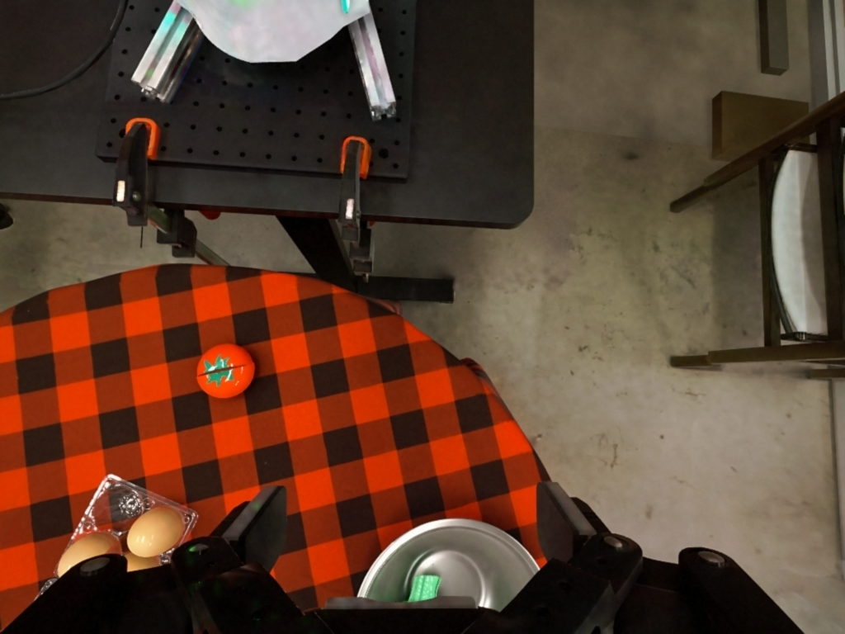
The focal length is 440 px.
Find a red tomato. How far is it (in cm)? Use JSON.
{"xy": [218, 356], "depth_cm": 47.5}
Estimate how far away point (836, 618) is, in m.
1.260
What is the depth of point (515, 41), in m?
0.496
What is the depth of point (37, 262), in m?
1.241
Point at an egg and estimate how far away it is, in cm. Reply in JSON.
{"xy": [145, 538], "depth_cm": 42.4}
